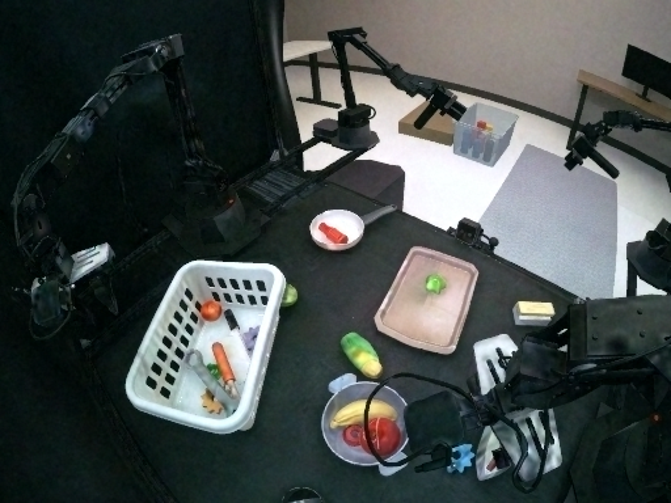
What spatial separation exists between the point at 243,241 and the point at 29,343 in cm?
47.8

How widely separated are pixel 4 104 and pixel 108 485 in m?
0.648

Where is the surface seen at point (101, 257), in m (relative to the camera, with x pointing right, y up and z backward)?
(-0.317, -0.008, -0.362)

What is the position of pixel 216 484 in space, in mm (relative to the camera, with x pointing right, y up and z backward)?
(-173, -340, -368)

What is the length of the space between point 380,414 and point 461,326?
8.28 inches

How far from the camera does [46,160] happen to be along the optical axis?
0.898ft

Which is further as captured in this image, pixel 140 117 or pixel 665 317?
pixel 140 117

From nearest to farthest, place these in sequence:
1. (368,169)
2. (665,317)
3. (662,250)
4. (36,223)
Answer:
(665,317) → (36,223) → (662,250) → (368,169)

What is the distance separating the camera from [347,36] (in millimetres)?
735

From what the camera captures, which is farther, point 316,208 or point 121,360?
point 316,208

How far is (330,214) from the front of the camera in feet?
2.426

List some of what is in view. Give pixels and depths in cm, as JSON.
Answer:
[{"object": "pinkish rectangular tray", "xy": [439, 316], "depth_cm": 54.6}, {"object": "yellow toy banana", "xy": [345, 418], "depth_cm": 40.8}, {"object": "yellow-topped rectangular block", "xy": [548, 307], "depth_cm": 50.0}, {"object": "frying pan", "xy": [344, 220], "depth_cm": 74.3}, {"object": "green toy vegetable", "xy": [358, 358], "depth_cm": 47.5}, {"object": "white basket", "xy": [190, 392], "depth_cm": 47.1}]

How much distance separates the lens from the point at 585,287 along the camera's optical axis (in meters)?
1.410

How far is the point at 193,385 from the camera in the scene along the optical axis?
1.574 feet

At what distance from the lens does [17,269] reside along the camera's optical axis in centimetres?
43.3

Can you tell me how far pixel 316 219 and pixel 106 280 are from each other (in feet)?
1.488

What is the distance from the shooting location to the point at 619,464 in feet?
0.793

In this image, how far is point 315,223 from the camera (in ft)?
2.370
